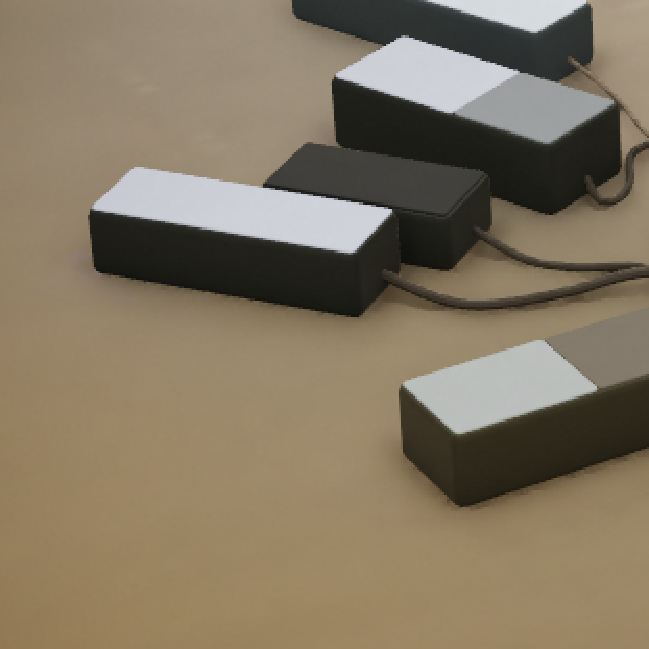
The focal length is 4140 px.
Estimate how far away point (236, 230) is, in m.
1.63
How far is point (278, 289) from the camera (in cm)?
163.2
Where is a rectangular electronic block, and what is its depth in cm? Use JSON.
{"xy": [282, 268], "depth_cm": 162.7}
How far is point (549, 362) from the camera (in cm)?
153.0
